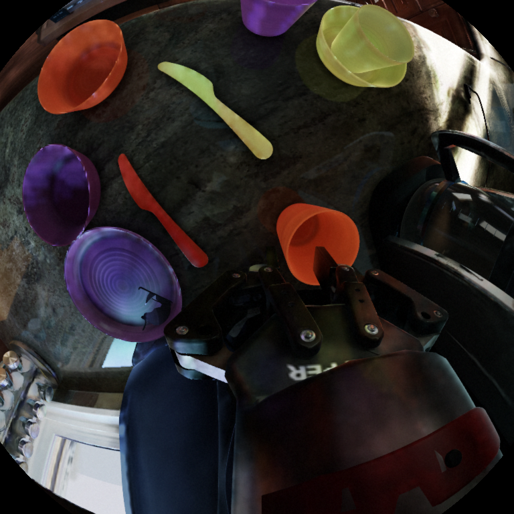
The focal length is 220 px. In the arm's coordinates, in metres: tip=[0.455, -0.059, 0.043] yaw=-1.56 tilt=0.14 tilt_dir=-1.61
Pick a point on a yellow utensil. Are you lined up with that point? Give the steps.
Yellow utensil: pixel (263, 146)
Where the gripper would land: (287, 248)
Gap right in the image ≈ -0.008 m
Gap up in the image ≈ 0.090 m
Image right, in the arm's axes = (cos(yaw), sin(yaw)) = (cos(-1.56), sin(-1.56)) = (0.011, -1.000)
Image up, in the arm's axes = (-sin(yaw), cos(yaw)) = (1.000, 0.011)
Move = gap right * image right + gap up * image up = -0.008 * (0.011, -1.000) + 0.090 * (1.000, 0.011) = (0.090, 0.009) m
Target = tip + move = (0.455, -0.059) + (0.090, 0.009) = (0.545, -0.050) m
Length of the move = sqrt(0.090^2 + 0.009^2) = 0.090 m
Lined up (within 0.02 m)? 0.090 >= 0.02, so no
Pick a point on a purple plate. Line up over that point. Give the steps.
Purple plate: pixel (112, 300)
Where the gripper would land: (287, 248)
Gap right in the image ≈ -0.232 m
Gap up in the image ≈ -0.102 m
Image right, in the arm's axes = (cos(yaw), sin(yaw)) = (cos(-1.56), sin(-1.56)) = (0.011, -1.000)
Image up, in the arm's axes = (-sin(yaw), cos(yaw)) = (1.000, 0.011)
Move = gap right * image right + gap up * image up = -0.232 * (0.011, -1.000) + (-0.102) * (1.000, 0.011) = (-0.105, 0.231) m
Target = tip + move = (0.455, -0.059) + (-0.105, 0.231) = (0.350, 0.172) m
Length of the move = sqrt((-0.105)^2 + 0.231^2) = 0.254 m
Lined up before moving (within 0.02 m)? 0.254 >= 0.02, so no
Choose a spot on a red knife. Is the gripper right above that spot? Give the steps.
Red knife: pixel (135, 185)
Where the gripper would land: (287, 248)
Gap right in the image ≈ -0.156 m
Gap up in the image ≈ 0.057 m
Image right, in the arm's axes = (cos(yaw), sin(yaw)) = (cos(-1.56), sin(-1.56)) = (0.011, -1.000)
Image up, in the arm's axes = (-sin(yaw), cos(yaw)) = (1.000, 0.011)
Move = gap right * image right + gap up * image up = -0.156 * (0.011, -1.000) + 0.057 * (1.000, 0.011) = (0.055, 0.157) m
Target = tip + move = (0.455, -0.059) + (0.055, 0.157) = (0.510, 0.098) m
Length of the move = sqrt(0.055^2 + 0.157^2) = 0.166 m
Lined up (within 0.02 m)? 0.166 >= 0.02, so no
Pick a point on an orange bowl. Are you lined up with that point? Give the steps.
Orange bowl: pixel (100, 68)
Where the gripper would land: (287, 248)
Gap right in the image ≈ -0.205 m
Gap up in the image ≈ 0.219 m
Image right, in the arm's axes = (cos(yaw), sin(yaw)) = (cos(-1.56), sin(-1.56)) = (0.011, -1.000)
Image up, in the arm's axes = (-sin(yaw), cos(yaw)) = (1.000, 0.011)
Move = gap right * image right + gap up * image up = -0.205 * (0.011, -1.000) + 0.219 * (1.000, 0.011) = (0.217, 0.207) m
Target = tip + move = (0.455, -0.059) + (0.217, 0.207) = (0.672, 0.148) m
Length of the move = sqrt(0.217^2 + 0.207^2) = 0.300 m
Lined up (within 0.02 m)? 0.300 >= 0.02, so no
